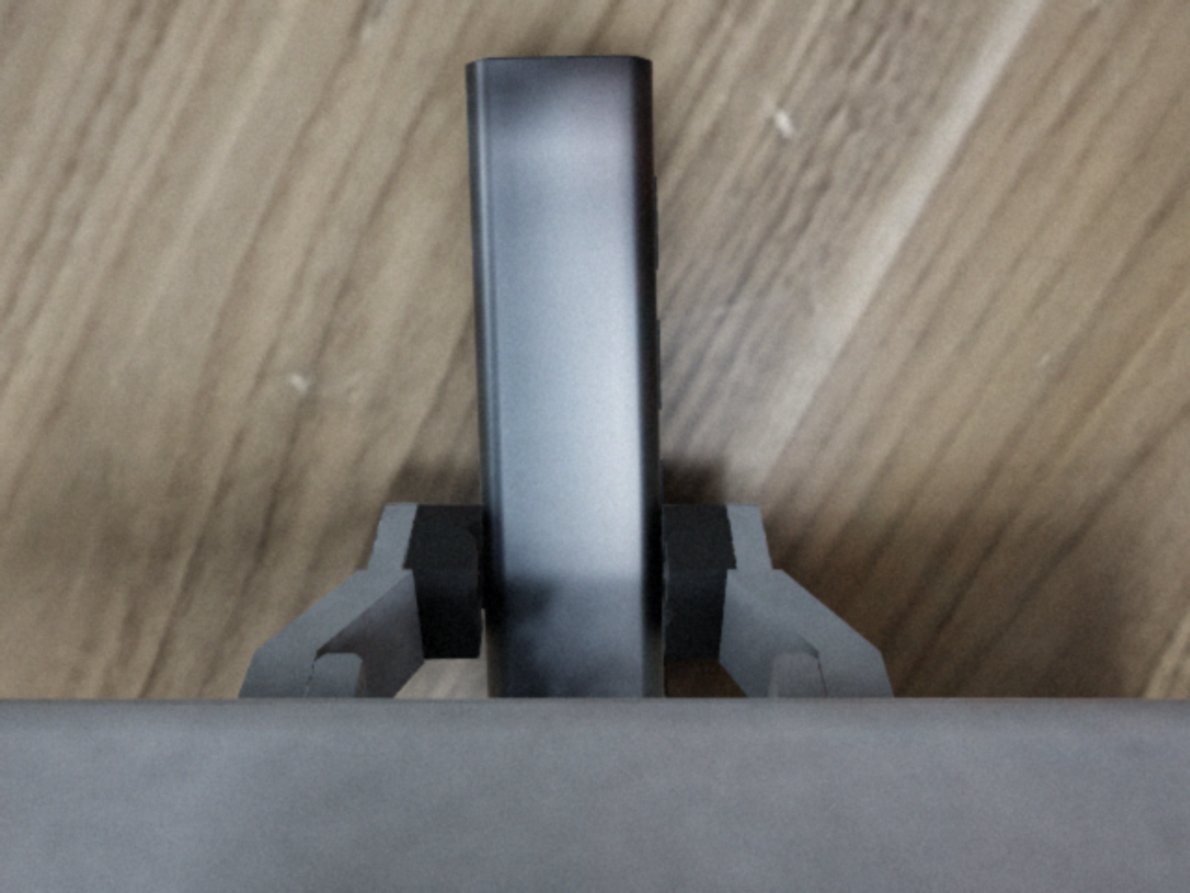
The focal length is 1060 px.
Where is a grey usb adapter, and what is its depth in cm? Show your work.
Position in the image: (562, 564)
Edges: (476, 381), (659, 374)
Size in pixels = √((659 − 476)² + (381 − 374)²) = 183 px
Actual size ≈ 2.7 cm
Depth = focal length × actual size / size in pixels = 1060 × 2.7 / 183 = 15.6 cm
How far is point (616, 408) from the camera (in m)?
0.157
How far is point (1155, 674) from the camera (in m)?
0.191
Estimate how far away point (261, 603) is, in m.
0.188
